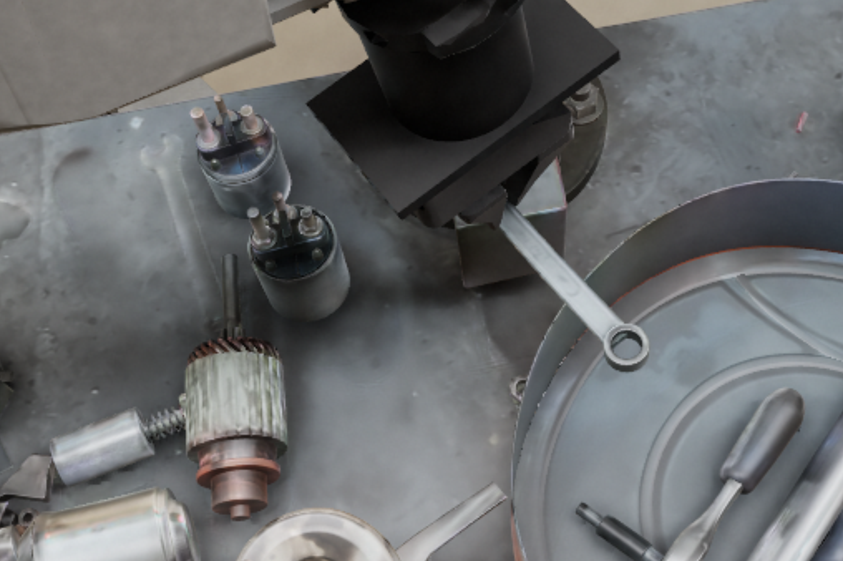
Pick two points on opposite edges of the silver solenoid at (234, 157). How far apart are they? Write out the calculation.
Real span ≈ 4.7 cm
Opposite edges: (204, 173), (276, 137)
Apparent span = sqrt((276 - 204)^2 + (173 - 137)^2) = 80 px
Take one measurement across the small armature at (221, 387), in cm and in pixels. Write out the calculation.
Real span ≈ 5.2 cm
Opposite edges: (186, 387), (283, 387)
Apparent span = 283 - 186 = 97 px
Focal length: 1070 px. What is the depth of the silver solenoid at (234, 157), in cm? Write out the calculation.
Depth = focal length * real span / apparent span = 1070 * 4.7 / 80 = 62.9 cm
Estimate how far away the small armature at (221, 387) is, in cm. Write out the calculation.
Depth = focal length * real span / apparent span = 1070 * 5.2 / 97 = 57.4 cm
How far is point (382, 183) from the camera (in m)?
0.39
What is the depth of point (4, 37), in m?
0.27
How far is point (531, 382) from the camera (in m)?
0.54
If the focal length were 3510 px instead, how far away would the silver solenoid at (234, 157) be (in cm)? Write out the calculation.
Depth = focal length * real span / apparent span = 3510 * 4.7 / 80 = 206.2 cm
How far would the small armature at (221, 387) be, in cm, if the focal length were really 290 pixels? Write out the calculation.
Depth = focal length * real span / apparent span = 290 * 5.2 / 97 = 15.5 cm
